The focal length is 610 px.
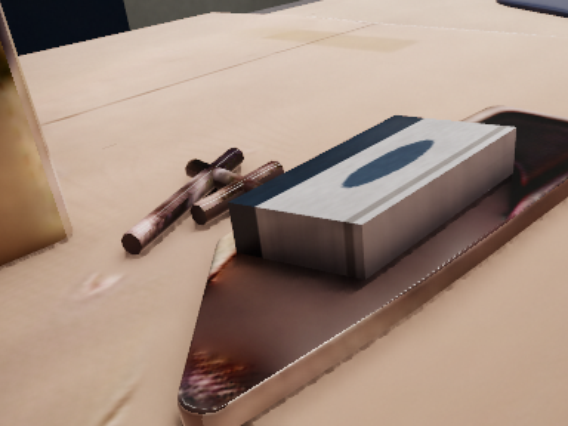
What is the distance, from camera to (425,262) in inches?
7.78

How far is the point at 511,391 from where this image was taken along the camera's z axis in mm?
156

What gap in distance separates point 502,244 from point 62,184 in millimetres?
220

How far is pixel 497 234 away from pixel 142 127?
0.250 meters

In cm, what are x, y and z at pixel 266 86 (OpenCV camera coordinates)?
(-1.2, -9.3, 44.5)

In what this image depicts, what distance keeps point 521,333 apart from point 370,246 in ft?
0.167

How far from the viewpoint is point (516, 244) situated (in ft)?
0.713

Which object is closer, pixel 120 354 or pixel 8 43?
pixel 120 354

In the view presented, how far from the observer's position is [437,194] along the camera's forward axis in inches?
8.24

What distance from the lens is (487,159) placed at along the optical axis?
22.9cm

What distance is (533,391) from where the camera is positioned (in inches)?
6.10

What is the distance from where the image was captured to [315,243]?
0.195 meters

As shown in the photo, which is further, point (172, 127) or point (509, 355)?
point (172, 127)

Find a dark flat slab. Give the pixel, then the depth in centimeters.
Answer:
(247, 352), 16.8 centimeters

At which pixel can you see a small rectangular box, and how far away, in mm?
(416, 178), 208 mm

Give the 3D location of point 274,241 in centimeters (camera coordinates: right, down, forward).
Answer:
(-0.3, 1.0, 20.4)

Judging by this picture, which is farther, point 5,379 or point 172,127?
point 172,127

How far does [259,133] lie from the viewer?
0.354 meters

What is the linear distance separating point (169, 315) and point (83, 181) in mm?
142
